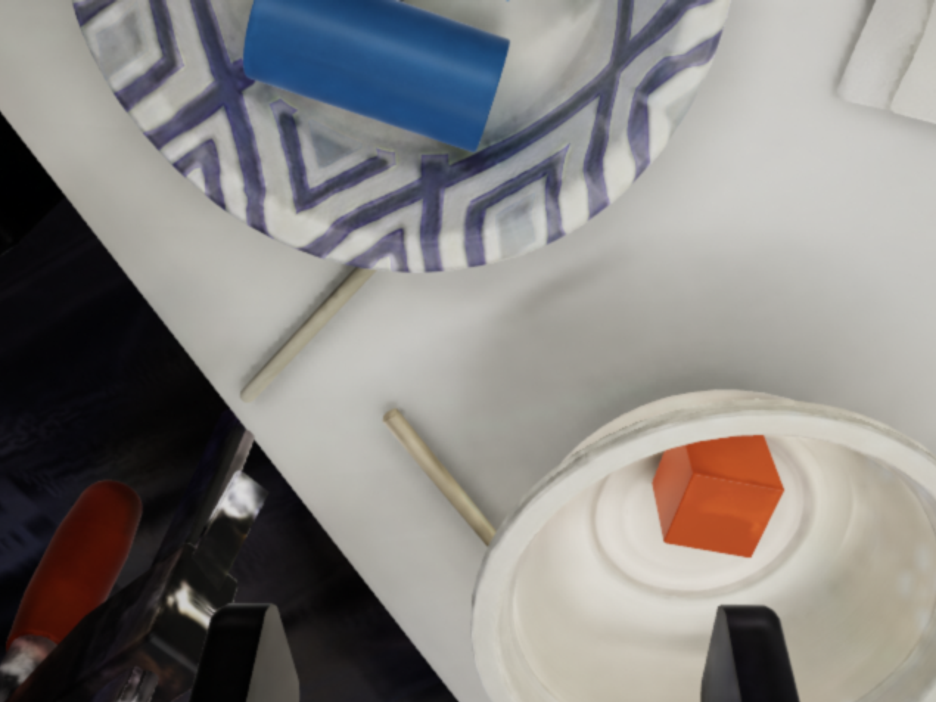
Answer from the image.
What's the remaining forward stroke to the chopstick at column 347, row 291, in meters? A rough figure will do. About 0.17 metres.
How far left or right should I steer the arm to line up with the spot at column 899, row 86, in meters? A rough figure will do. 0.11 metres to the right, more or less.
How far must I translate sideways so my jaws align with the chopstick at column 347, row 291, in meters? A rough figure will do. That's 0.05 metres to the left.
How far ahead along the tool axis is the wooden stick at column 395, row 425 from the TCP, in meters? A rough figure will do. 0.16 metres forward.
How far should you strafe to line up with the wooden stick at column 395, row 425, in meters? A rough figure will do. Approximately 0.04 metres to the left.
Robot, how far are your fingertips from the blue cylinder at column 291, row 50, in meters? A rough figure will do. Estimated at 0.16 metres.
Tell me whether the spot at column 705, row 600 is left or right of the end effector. right
